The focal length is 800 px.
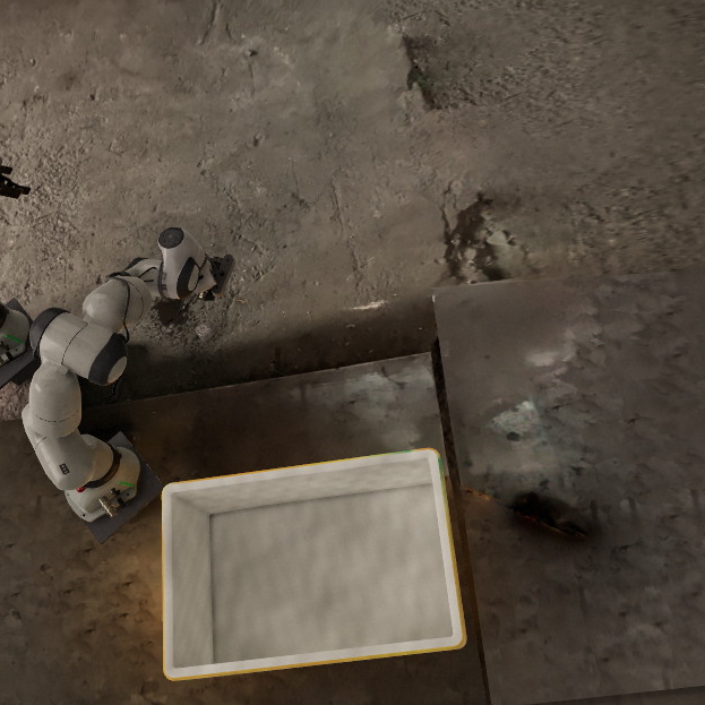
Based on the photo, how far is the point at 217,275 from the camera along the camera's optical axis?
2204 mm

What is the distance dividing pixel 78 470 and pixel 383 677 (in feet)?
3.159

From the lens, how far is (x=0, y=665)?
89.97 inches

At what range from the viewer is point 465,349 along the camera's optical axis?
93.96 inches

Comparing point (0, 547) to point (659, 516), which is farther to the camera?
point (0, 547)

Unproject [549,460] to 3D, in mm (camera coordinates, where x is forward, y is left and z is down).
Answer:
(2245, -557, 304)

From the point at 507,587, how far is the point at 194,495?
877 millimetres

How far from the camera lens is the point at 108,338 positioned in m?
1.749

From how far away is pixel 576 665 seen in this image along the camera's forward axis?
206.4 cm

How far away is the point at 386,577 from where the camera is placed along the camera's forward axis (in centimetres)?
215.5

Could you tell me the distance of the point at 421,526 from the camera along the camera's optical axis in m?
2.188

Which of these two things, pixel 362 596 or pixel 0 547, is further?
pixel 0 547

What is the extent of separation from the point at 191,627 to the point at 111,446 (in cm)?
52.3

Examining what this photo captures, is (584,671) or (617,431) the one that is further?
(617,431)

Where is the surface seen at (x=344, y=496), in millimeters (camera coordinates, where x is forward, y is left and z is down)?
(2252, 22, 406)

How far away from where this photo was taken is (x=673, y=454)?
2200mm

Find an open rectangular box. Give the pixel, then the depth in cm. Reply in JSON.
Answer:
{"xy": [292, 605], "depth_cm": 216.8}

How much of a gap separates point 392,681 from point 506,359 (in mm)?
956
